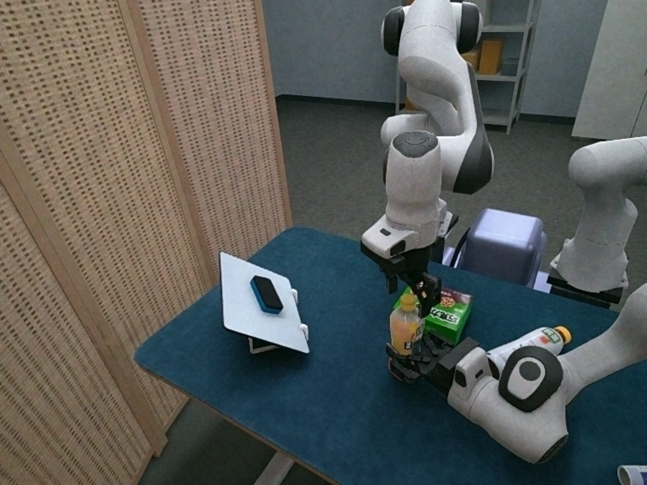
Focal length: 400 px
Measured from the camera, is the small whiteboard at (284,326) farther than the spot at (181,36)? No
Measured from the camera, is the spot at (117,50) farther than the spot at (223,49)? No
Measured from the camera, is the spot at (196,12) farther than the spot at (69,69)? Yes
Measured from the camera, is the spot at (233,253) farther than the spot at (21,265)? Yes
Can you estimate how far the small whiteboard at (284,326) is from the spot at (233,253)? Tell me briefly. Somewhere around 0.90 meters.
